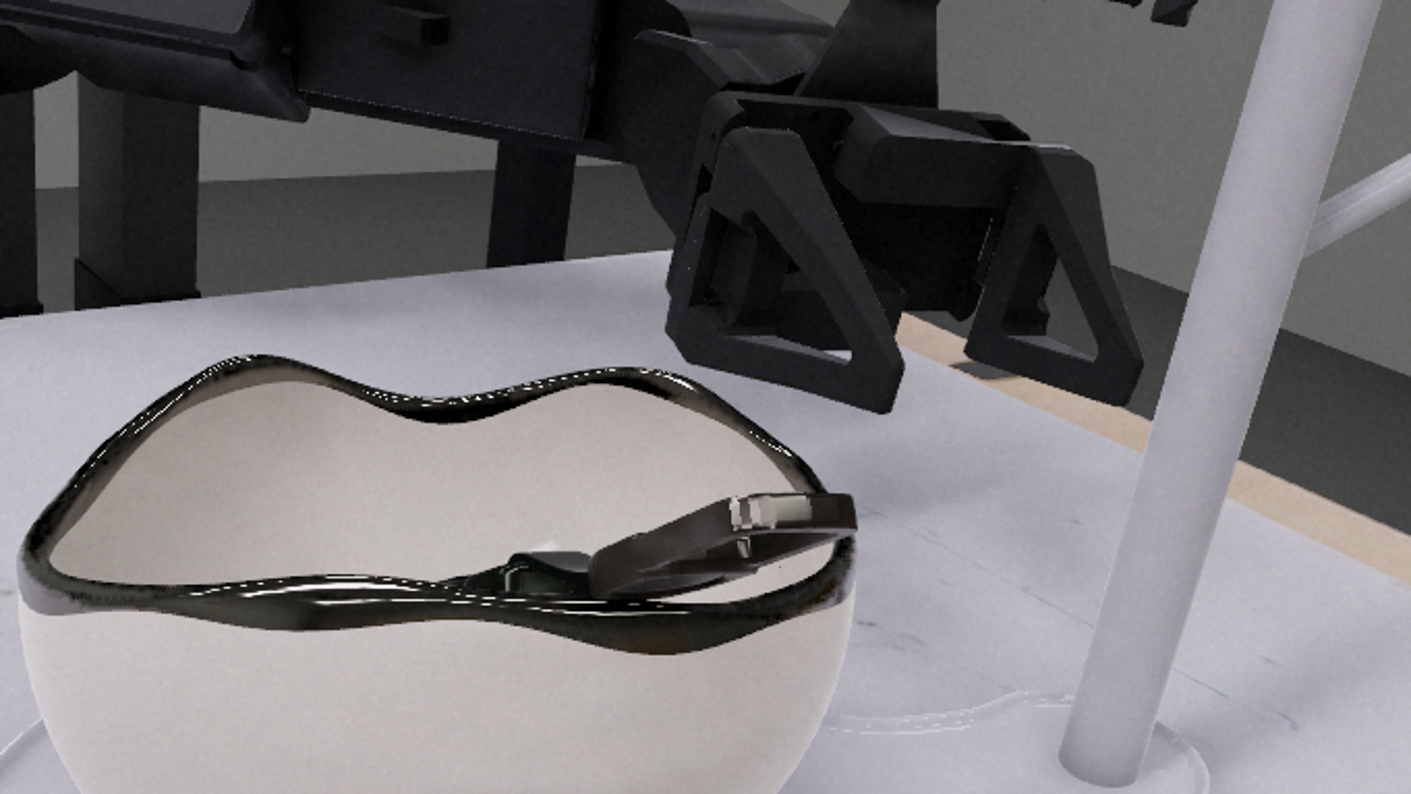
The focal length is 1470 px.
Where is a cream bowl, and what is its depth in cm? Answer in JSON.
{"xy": [579, 788], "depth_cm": 20.2}
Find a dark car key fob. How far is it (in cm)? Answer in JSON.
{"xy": [740, 531], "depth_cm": 16.9}
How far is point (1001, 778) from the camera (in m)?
0.329
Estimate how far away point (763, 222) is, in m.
0.377
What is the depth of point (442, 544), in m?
0.315
